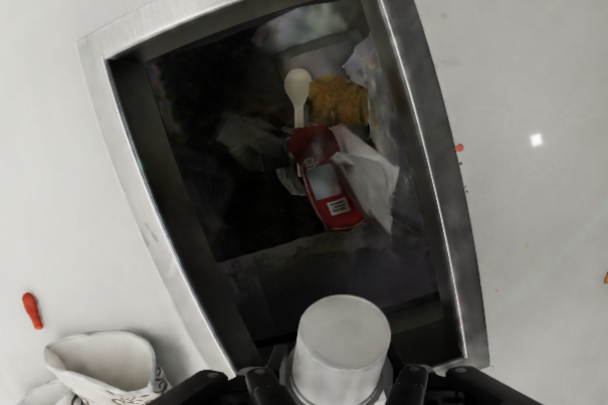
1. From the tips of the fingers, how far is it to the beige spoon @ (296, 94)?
About 14.4in straight-line.
